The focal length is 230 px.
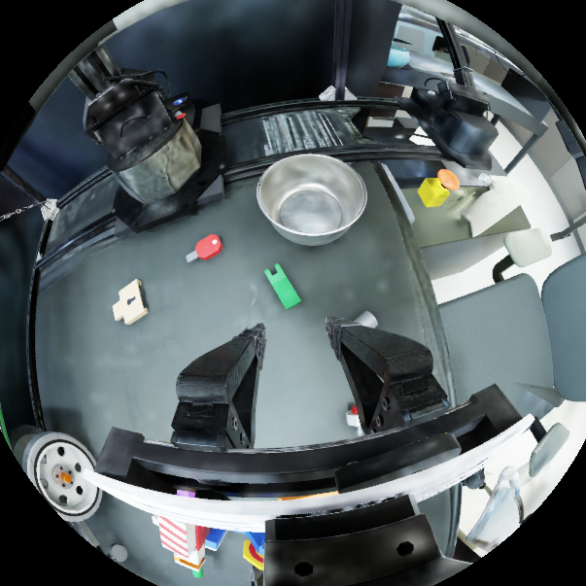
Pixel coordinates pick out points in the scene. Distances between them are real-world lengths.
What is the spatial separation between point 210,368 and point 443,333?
256 millimetres

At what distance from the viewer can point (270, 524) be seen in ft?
0.080

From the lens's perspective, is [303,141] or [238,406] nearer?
[238,406]

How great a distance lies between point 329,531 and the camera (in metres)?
0.022

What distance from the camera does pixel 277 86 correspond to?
0.312 meters

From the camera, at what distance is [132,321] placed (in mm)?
241

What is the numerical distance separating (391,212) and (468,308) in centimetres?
31.9

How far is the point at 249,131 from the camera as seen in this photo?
321mm

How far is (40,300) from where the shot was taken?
0.268 m

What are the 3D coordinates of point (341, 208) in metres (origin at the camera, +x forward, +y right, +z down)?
(0.267, 0.061, -0.107)

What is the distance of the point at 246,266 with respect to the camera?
25.4 cm

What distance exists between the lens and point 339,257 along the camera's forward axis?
0.825ft

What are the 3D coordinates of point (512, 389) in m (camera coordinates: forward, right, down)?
(0.325, 0.535, 0.239)

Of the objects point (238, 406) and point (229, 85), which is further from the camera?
point (229, 85)

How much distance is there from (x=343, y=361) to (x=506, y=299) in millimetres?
572

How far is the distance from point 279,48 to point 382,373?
478mm

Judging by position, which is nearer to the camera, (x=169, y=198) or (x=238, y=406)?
(x=238, y=406)
